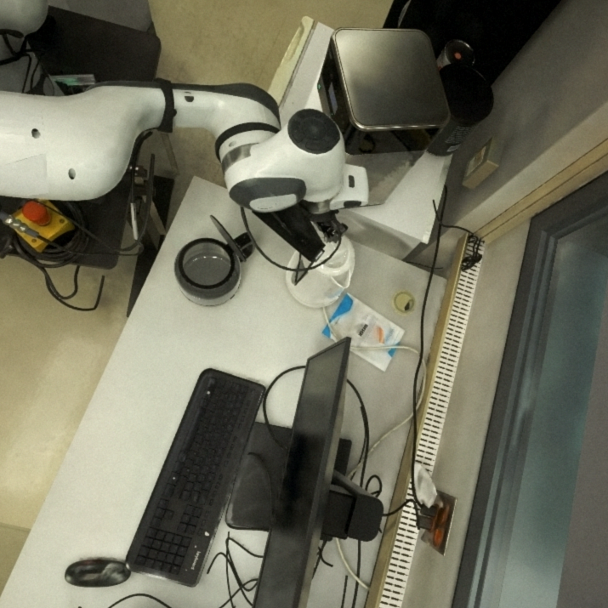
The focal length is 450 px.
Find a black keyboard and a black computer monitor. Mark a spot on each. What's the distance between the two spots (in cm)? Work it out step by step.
Black keyboard: at (207, 473), depth ≈ 102.7 cm
Black computer monitor: at (308, 516), depth ≈ 63.0 cm
Gap across the image ≈ 29.4 cm
Depth gap = 102.7 − 63.0 = 39.7 cm
Distance = √(gap across the image² + depth gap²) = √(29.4² + 39.7²) = 49.4 cm
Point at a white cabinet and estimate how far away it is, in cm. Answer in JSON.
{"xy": [298, 48], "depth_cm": 118.2}
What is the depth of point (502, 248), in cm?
113.5
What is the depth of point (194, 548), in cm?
98.6
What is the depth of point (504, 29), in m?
1.105
